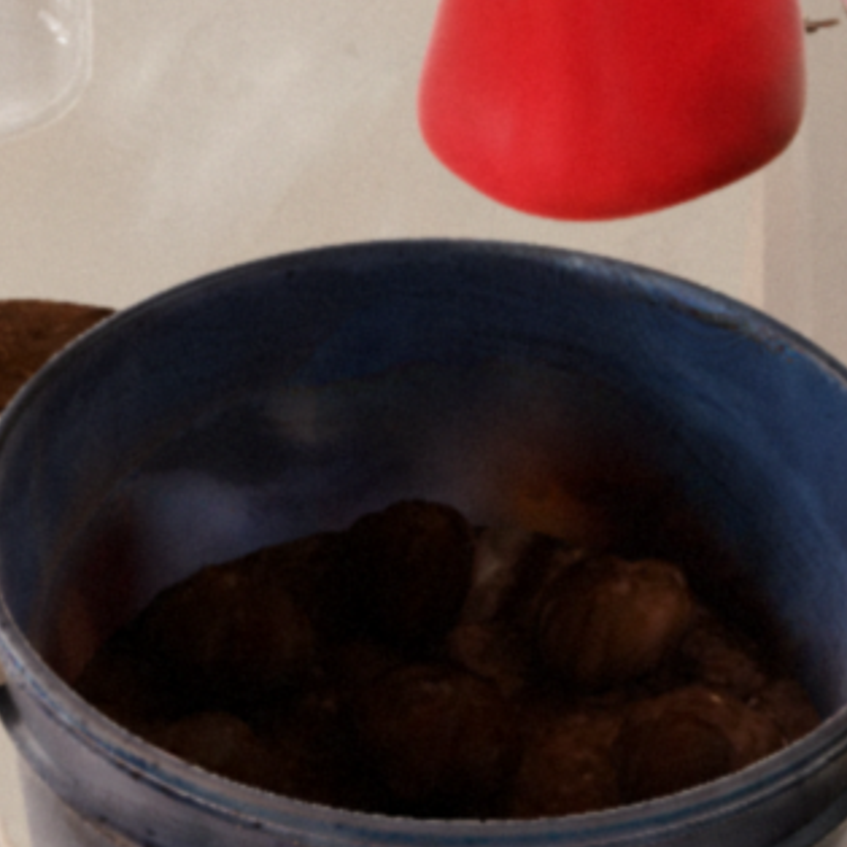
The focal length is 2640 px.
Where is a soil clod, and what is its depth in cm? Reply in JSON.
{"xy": [621, 640], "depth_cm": 49.3}
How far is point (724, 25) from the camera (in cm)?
77.3
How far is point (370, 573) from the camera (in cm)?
51.0
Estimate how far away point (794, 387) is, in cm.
48.5
